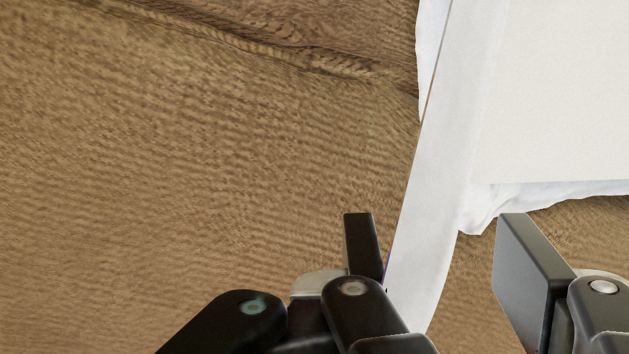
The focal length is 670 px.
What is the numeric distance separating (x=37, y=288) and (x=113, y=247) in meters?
0.036

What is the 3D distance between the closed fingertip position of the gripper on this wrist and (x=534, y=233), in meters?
0.027

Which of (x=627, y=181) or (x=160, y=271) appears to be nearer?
(x=160, y=271)

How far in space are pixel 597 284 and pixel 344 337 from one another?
0.051 meters

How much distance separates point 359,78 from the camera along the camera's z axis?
29.9cm

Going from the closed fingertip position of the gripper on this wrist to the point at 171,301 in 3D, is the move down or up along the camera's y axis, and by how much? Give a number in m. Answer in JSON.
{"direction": "down", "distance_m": 0.036}

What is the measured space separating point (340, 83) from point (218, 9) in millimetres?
62

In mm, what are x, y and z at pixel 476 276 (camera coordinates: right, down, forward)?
(79, 48, 326)

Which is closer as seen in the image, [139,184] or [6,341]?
[139,184]

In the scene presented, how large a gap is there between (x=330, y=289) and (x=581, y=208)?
0.808 feet

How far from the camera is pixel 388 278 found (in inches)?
5.22

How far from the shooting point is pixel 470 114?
0.149 m

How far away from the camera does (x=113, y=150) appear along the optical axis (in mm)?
262

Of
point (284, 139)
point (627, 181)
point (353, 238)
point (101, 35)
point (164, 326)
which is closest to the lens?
point (353, 238)

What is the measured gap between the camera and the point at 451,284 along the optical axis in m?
0.322

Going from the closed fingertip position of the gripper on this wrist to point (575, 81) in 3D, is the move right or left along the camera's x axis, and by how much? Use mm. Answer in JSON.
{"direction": "right", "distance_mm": 75}

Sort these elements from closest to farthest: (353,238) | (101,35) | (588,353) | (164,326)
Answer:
(588,353) < (353,238) < (101,35) < (164,326)

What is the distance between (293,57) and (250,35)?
0.83 inches

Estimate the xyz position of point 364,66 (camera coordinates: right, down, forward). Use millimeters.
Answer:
(22, -49, 302)

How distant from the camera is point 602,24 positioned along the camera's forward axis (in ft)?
0.858

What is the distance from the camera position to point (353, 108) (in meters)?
0.292

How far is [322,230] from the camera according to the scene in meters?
0.294

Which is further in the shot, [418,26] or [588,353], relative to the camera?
[418,26]

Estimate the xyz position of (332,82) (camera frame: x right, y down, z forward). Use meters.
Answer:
(0.008, -0.041, 0.292)

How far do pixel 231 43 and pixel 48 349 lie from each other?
0.513ft

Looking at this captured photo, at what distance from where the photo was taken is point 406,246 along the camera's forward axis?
0.134 m

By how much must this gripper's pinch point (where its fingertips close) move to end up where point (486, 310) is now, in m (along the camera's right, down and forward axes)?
(0.056, 0.049, 0.164)
